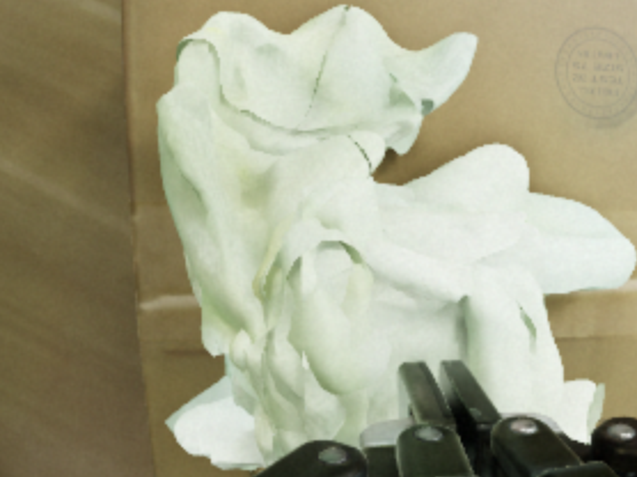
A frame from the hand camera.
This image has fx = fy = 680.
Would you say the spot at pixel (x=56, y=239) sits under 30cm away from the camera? no
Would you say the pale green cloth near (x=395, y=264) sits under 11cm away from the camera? no
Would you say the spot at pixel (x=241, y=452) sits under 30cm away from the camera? yes
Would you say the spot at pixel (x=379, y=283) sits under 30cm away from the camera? yes
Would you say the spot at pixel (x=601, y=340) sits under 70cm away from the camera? yes
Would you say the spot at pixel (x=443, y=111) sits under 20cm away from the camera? no
